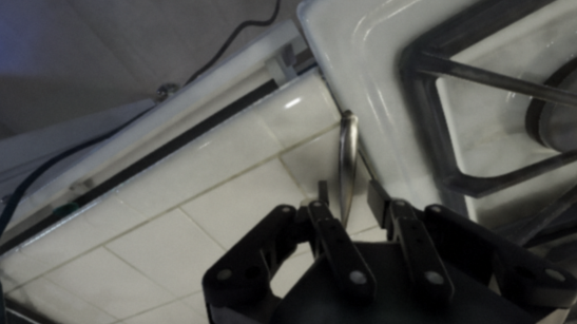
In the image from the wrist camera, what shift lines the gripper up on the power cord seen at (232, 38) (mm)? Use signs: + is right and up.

-181, 181

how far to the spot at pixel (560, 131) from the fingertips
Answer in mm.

179

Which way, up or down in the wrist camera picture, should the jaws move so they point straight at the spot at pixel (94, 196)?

down

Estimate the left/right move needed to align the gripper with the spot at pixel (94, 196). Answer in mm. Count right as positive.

-373

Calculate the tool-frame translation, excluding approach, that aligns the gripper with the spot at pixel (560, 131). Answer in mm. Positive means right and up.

172, 49

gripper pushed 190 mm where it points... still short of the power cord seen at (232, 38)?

Yes.

